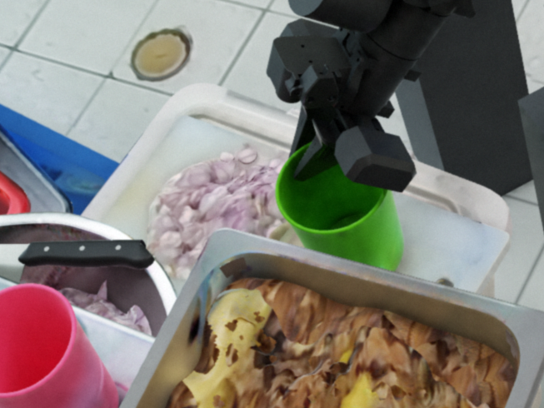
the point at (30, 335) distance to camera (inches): 42.4
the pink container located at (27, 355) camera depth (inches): 42.9
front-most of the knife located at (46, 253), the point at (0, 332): point at (0, 332)
